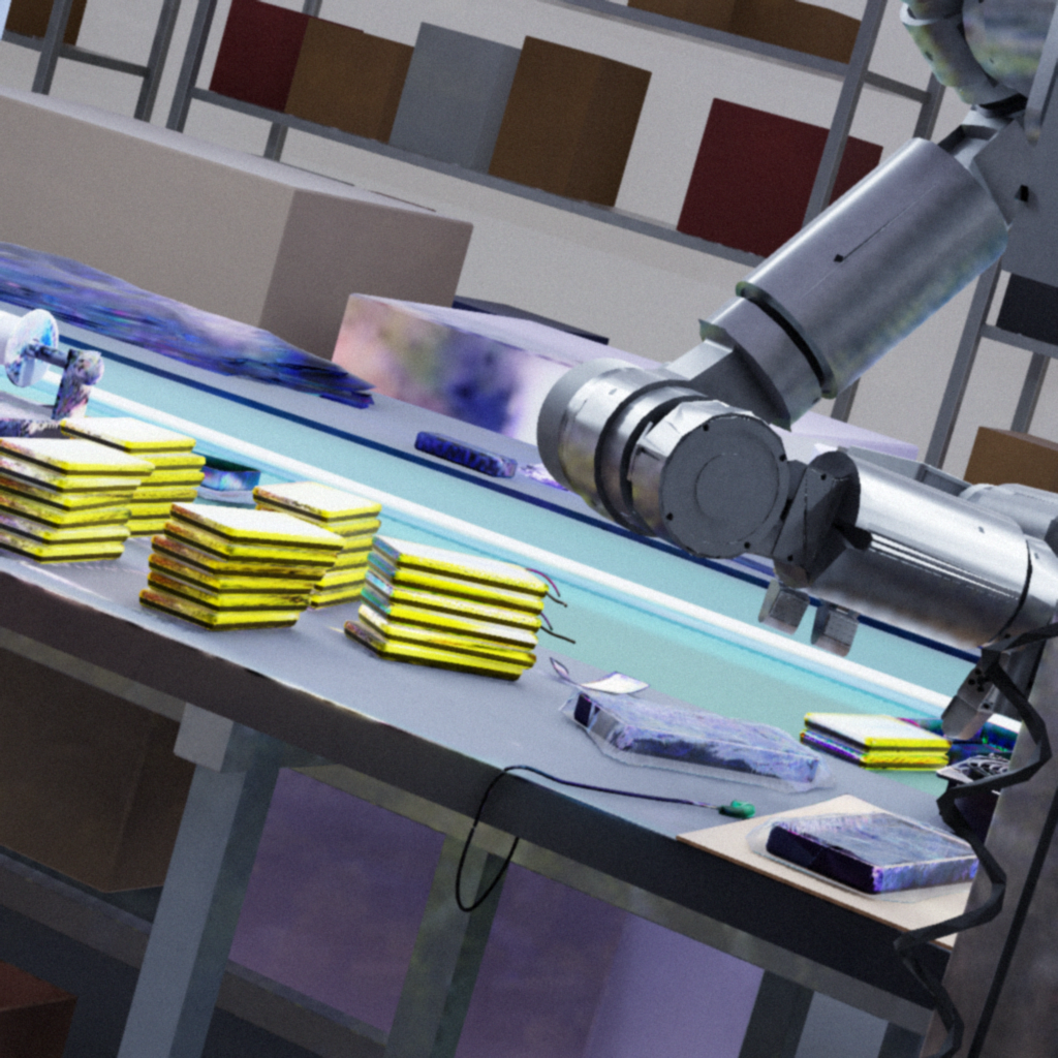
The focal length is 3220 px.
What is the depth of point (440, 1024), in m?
2.40
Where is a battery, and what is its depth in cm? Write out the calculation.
Pixel: (421, 565)
Opposite edges: (366, 556), (554, 597)
Span in the image = √((554 - 366)² + (597 - 556)²) = 192 px
Physical span ≈ 13.0 cm
Distance = focal length · physical span / span in the image = 3220 · 13.0 / 192 = 218.0 cm
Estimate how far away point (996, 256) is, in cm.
165.8
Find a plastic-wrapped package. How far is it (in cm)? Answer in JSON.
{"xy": [620, 716], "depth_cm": 204.7}
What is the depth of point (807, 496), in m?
1.58
